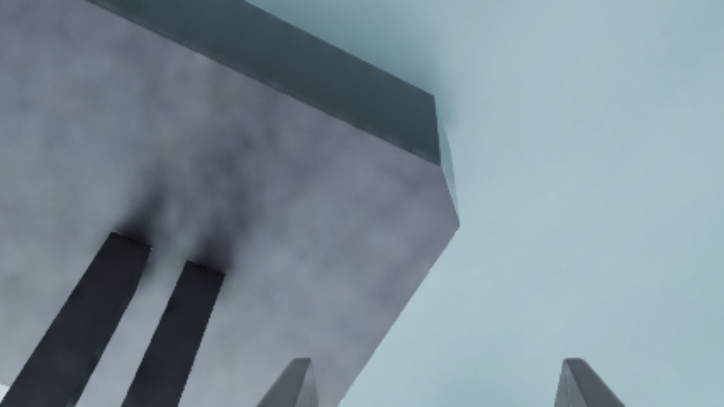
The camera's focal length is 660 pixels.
Q1. how far apart the surface at (133, 82) and the surface at (289, 373)
[A] 5038 mm [B] 2594 mm [C] 1335 mm [D] 688 mm
A1. [D] 688 mm

Q2. is the surface at (343, 267) more distant from the lens than the surface at (277, 392)
[A] No [B] Yes
A2. [B] Yes

Q3. Which is the more faraway one, the surface at (321, 340) or the surface at (289, 373)?
[A] the surface at (289, 373) [B] the surface at (321, 340)
A3. [B] the surface at (321, 340)

